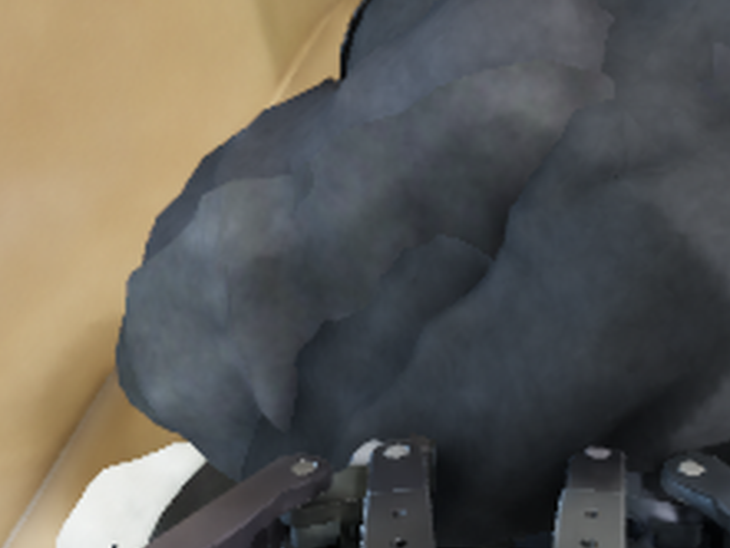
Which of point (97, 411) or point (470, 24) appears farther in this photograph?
point (97, 411)

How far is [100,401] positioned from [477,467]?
0.427 m

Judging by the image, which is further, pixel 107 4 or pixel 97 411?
pixel 97 411

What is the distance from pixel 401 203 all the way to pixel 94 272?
0.361m

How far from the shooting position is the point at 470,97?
0.514 ft

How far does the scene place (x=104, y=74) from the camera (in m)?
0.442

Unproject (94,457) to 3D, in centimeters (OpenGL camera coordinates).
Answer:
(-16.6, -11.6, -52.6)

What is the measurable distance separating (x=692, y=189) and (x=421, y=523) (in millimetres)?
80

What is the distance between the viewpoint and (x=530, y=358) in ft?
0.490

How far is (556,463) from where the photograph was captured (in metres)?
0.156

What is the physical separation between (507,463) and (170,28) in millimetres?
390

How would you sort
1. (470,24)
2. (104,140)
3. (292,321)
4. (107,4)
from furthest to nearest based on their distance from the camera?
(104,140) → (107,4) → (292,321) → (470,24)

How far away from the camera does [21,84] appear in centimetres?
40.5

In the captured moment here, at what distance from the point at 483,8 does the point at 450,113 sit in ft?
0.080

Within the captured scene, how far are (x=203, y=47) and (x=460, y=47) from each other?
0.368 metres

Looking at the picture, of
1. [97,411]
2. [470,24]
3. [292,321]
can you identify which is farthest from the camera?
[97,411]

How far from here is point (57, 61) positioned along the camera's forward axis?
16.37 inches

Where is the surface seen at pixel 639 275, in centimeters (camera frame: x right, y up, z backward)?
(5.4, -0.1, -13.6)

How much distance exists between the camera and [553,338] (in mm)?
146

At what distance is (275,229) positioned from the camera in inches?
8.29

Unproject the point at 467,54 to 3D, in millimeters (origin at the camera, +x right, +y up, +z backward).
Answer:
(23, 48, -158)

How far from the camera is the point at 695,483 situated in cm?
13.7
